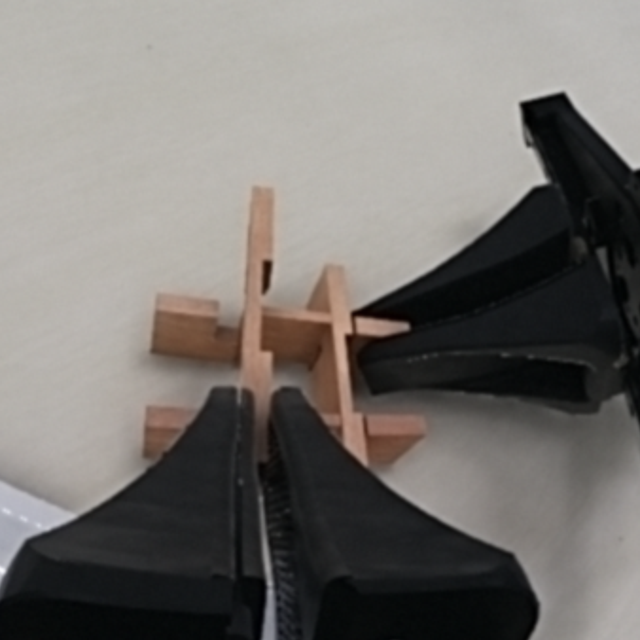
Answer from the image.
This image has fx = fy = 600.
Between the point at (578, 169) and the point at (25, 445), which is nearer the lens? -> point at (25, 445)
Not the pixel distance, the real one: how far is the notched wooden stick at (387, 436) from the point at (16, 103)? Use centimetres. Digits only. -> 19.8
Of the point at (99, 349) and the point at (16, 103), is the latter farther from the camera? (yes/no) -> yes
